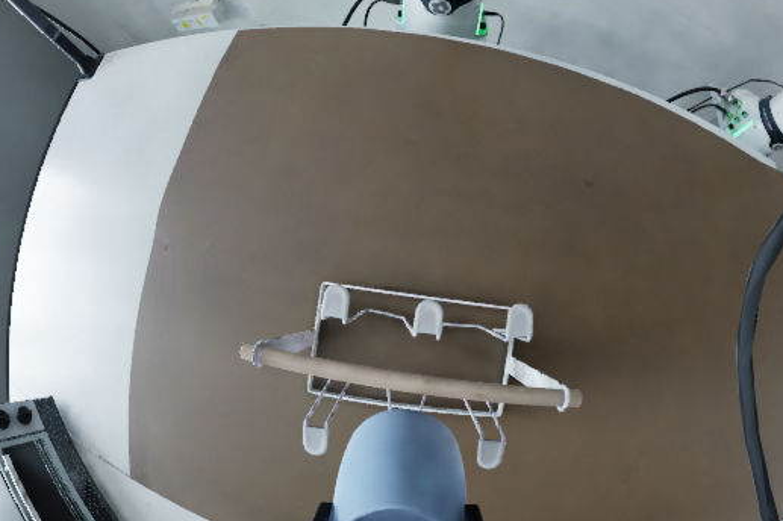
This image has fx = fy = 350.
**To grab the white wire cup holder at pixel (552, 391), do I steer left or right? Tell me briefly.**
Right, no doubt.

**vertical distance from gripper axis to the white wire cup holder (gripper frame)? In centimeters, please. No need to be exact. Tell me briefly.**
It's 4 cm up.

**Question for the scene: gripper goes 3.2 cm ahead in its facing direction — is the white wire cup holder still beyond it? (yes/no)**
Yes

